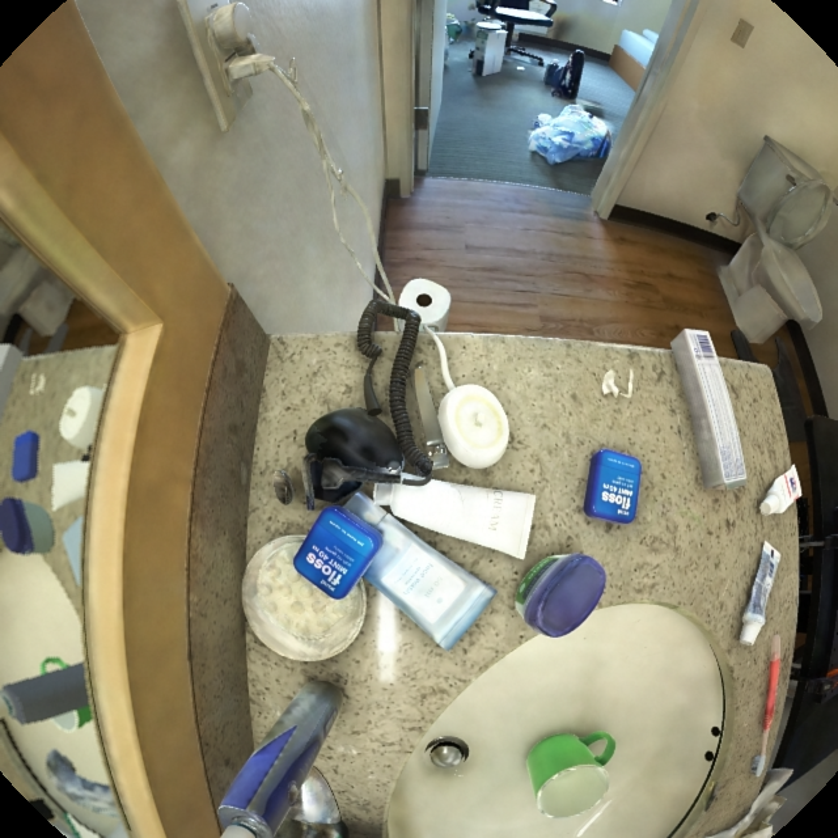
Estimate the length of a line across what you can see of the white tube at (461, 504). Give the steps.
Physical size: about 3.4 cm
Endpoints: (455, 536), (465, 486)
Size in the image = sqrt((465 - 455)^2 + (536 - 486)^2) = 51 px
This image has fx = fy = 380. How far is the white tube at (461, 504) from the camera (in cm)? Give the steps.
Distance from the camera = focal length * physical size / size in the image = 380 * 3.4 / 51 = 25.3 cm
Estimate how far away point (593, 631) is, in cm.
31.5
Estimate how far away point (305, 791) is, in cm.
17.3
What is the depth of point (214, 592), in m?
0.192
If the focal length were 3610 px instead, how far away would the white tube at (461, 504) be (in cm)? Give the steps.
Distance from the camera = focal length * physical size / size in the image = 3610 * 3.4 / 51 = 240.7 cm
